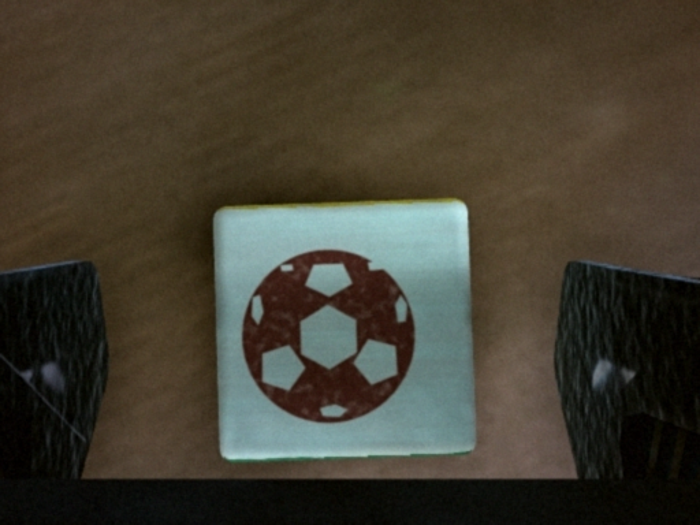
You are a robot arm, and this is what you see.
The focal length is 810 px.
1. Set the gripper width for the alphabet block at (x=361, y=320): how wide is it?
The true width of the alphabet block at (x=361, y=320) is 3.0 cm.
